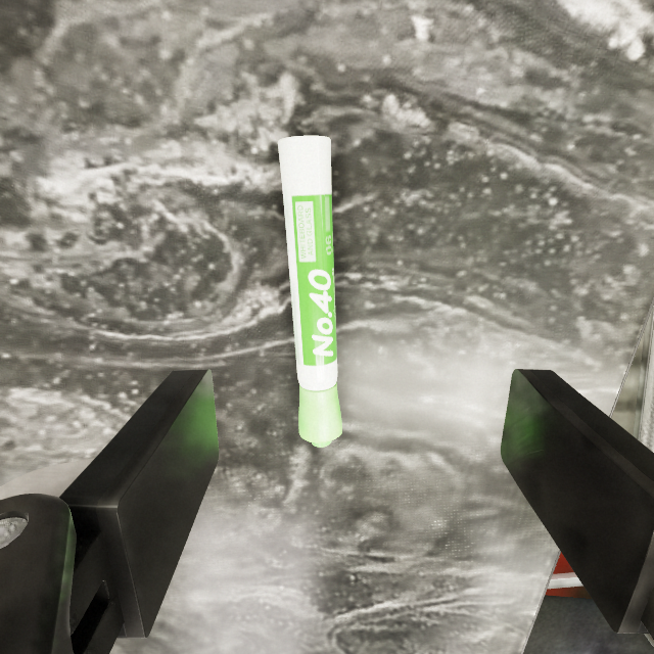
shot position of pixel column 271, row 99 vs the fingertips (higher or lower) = higher
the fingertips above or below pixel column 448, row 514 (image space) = above
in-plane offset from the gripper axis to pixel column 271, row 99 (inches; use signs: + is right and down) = -1, -3
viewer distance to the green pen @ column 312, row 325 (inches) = 6
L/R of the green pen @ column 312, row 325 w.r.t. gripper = left
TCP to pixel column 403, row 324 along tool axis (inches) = 3
